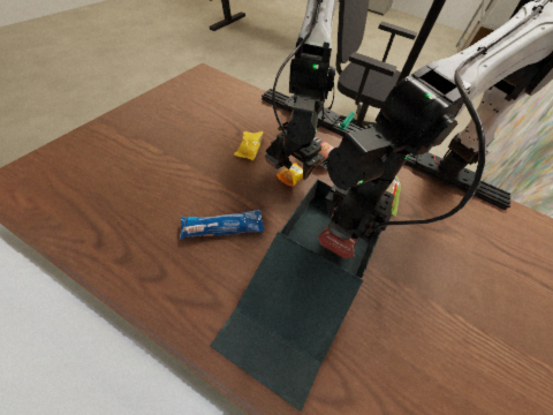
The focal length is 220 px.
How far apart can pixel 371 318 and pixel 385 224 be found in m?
0.284

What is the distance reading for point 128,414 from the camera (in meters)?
0.278

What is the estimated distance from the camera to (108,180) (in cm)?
66.0

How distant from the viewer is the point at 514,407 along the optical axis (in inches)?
13.33

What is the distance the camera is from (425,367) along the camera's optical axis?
1.262 ft

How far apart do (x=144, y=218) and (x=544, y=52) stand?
79.5 centimetres

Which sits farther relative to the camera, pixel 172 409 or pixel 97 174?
pixel 97 174

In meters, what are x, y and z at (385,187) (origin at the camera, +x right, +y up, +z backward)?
(0.181, 0.033, -0.323)

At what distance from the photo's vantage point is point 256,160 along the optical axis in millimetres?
684

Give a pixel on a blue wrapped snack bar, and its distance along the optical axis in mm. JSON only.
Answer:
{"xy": [226, 227], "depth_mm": 534}

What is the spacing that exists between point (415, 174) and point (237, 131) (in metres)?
0.604

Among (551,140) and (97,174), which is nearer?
(97,174)

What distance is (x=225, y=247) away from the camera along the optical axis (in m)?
0.542

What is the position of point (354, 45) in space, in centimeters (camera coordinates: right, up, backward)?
(54.0, 107.8, -136.3)

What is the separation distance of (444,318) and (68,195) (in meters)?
0.948

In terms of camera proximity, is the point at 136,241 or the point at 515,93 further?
the point at 136,241

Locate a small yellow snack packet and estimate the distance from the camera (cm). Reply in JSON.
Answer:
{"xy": [290, 173], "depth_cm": 61.9}

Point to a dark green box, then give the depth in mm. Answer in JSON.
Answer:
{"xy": [274, 344], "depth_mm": 428}

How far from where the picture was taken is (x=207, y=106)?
2.710ft

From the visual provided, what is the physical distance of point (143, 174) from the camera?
66.7cm
